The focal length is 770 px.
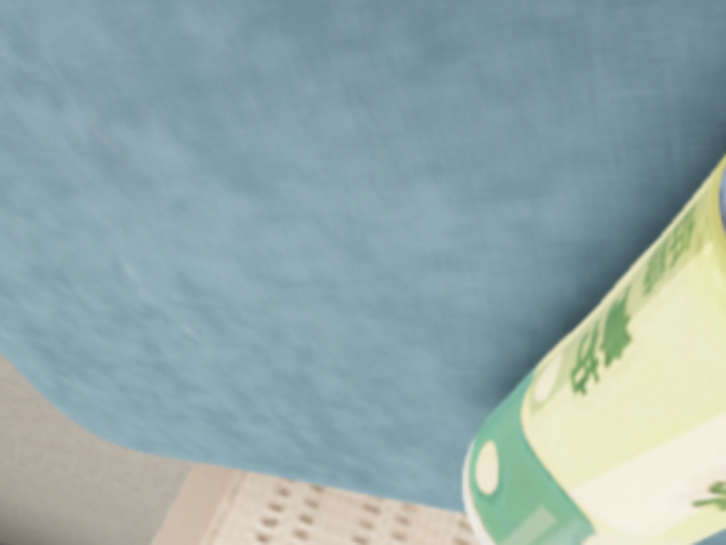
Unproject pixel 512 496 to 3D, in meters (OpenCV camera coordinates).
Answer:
(0.043, 0.064, 0.225)

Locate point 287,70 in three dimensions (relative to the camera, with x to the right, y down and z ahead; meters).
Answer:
(-0.021, -0.056, 0.211)

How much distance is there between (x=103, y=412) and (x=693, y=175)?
35.6cm

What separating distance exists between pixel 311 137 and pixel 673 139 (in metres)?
0.098

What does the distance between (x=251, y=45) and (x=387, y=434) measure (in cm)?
19.4

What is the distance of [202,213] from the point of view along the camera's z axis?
0.271m

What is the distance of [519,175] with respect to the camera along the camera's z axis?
0.211m

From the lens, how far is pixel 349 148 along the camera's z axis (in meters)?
0.224

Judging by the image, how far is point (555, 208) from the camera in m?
0.215

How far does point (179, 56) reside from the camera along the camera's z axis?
0.220 metres

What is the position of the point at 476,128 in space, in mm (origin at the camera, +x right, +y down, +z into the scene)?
(30, -38, 204)

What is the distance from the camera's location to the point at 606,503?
19.5 cm

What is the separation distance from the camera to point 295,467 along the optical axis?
0.404 m

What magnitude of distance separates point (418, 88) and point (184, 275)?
0.144m

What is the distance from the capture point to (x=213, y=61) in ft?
0.713

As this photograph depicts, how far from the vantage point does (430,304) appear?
26.5cm

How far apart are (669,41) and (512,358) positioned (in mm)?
130
